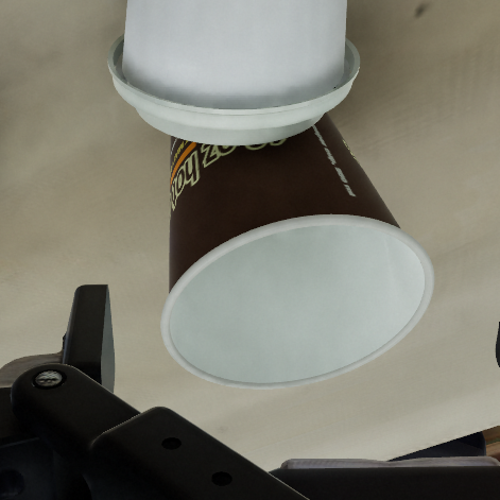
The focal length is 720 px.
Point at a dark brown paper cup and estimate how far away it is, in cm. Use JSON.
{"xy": [292, 310], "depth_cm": 28.2}
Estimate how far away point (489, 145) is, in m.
0.335
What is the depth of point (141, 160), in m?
0.321
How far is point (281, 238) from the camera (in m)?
0.302
